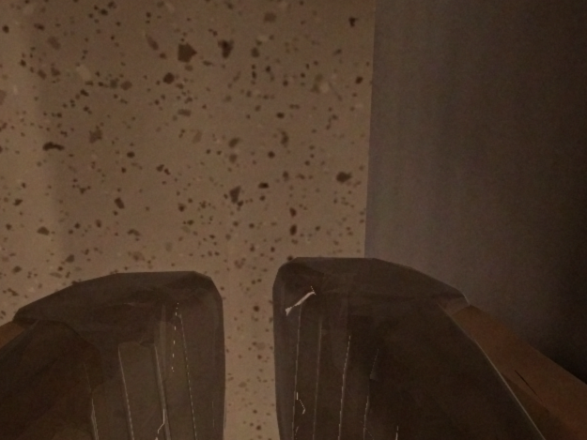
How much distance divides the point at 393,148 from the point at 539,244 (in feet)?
0.263

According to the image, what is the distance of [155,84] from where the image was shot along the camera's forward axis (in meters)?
0.805

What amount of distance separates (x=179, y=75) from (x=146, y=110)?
5.3 centimetres

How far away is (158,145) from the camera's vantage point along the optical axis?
83.6 centimetres

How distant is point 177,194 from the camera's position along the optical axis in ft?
2.833

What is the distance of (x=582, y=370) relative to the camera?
65 millimetres

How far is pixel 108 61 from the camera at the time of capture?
31.14 inches

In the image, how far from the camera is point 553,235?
71 mm

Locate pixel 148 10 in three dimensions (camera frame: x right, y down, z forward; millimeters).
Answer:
(-143, -207, 770)

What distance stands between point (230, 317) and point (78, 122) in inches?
11.60

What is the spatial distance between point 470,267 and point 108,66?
2.438 feet

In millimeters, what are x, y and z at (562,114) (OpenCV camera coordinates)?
(23, -9, 68)

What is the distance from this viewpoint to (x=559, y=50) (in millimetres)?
69

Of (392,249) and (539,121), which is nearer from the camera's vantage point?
(539,121)

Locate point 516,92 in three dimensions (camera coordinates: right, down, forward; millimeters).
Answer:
(23, -13, 80)

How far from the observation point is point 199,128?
0.829 m

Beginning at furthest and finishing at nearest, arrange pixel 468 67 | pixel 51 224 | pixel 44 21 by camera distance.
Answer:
pixel 51 224
pixel 44 21
pixel 468 67

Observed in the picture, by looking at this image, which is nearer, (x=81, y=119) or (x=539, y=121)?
(x=539, y=121)

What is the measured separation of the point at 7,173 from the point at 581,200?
2.780 feet

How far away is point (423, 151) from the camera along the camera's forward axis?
4.97 inches

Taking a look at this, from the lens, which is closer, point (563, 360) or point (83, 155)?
point (563, 360)

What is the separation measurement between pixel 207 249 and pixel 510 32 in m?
0.826

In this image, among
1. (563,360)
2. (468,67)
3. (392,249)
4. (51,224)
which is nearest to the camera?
(563,360)
